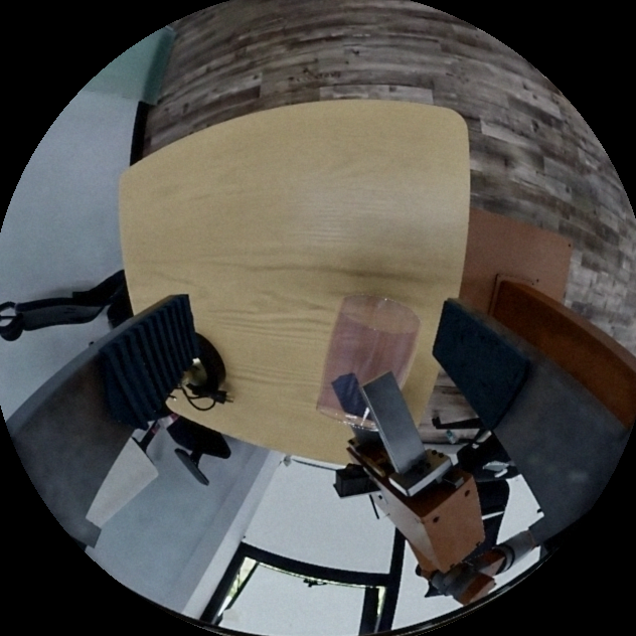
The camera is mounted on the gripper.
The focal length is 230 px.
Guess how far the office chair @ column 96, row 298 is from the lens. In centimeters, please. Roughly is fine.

67

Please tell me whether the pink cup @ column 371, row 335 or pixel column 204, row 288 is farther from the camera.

pixel column 204, row 288

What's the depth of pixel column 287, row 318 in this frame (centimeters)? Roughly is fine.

30

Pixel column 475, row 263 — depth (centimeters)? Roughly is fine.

59

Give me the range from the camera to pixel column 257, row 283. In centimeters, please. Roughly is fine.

29

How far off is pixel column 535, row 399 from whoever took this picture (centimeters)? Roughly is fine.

3

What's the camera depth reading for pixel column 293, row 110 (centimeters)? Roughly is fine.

19

